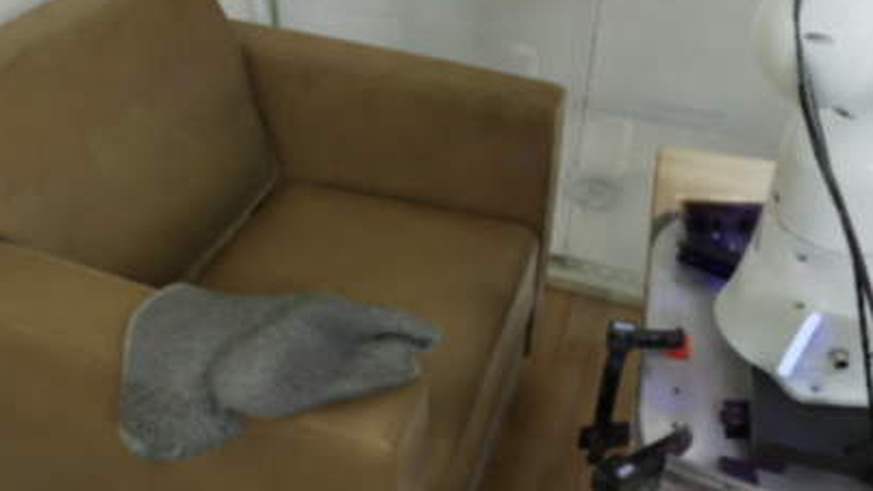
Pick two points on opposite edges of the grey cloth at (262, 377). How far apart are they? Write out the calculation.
True size ≈ 28.4 cm
Endpoints: (124, 371), (402, 384)
Size in pixels = √((402 − 124)² + (384 − 371)²) = 278 px
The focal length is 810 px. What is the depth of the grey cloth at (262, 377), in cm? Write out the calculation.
Depth = focal length × true size / size in pixels = 810 × 28.4 / 278 = 82.7 cm
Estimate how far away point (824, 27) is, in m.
0.534
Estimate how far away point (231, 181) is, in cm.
142.4
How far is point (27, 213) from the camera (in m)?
1.039
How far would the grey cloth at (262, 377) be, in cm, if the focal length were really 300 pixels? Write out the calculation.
Depth = focal length × true size / size in pixels = 300 × 28.4 / 278 = 30.6 cm
